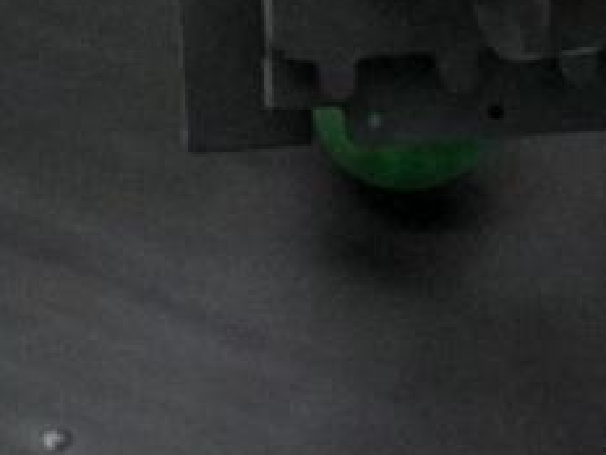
The camera is separated from pixel (x=330, y=71) by 1.15 metres.
The camera is separated from pixel (x=586, y=307) by 1.26 metres.
The camera is separated from pixel (x=518, y=296) by 1.26 metres.
The camera is separated from pixel (x=380, y=236) by 1.27 metres.
The camera is separated from pixel (x=257, y=166) by 1.29 metres.
The camera is separated from pixel (x=536, y=315) by 1.25 metres.
In camera coordinates, pixel (x=447, y=176) has a depth of 1.27 metres.
